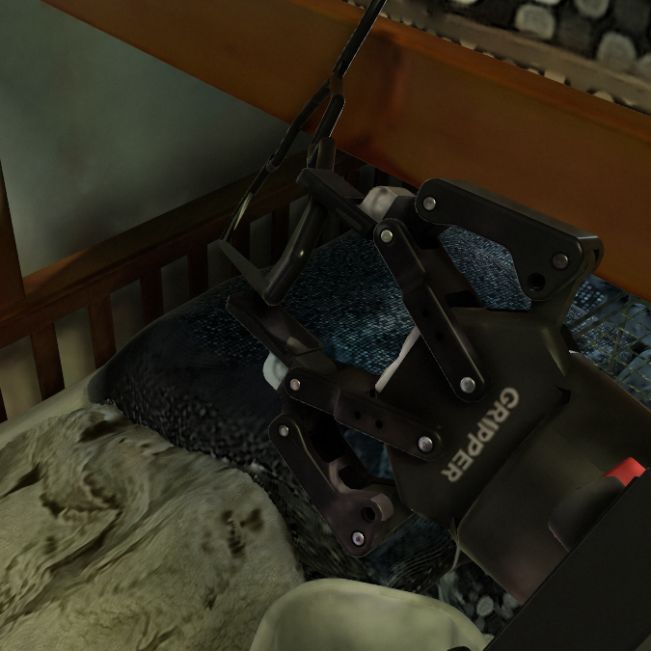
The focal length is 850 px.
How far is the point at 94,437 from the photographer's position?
3.564ft

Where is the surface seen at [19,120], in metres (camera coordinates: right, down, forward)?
(-0.438, -0.295, 1.206)

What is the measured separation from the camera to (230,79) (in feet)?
2.01

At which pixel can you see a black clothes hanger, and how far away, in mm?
[280, 273], 301 mm

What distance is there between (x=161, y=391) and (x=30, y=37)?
0.52 m

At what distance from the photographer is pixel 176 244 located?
1.36 meters

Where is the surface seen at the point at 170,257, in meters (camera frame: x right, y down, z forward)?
(-0.249, -0.109, 1.363)

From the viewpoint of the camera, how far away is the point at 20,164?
124.4 cm

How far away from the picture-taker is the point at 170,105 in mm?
1402

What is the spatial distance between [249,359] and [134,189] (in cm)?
48.4

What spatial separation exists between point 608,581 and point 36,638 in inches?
30.35

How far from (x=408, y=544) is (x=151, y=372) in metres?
0.39

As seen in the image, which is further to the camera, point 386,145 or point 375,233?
point 386,145

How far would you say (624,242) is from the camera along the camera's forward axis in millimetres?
450

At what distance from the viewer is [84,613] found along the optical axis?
0.85 m

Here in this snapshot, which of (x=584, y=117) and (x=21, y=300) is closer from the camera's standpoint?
(x=584, y=117)

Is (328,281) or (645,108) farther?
(328,281)

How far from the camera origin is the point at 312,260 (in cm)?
131.7
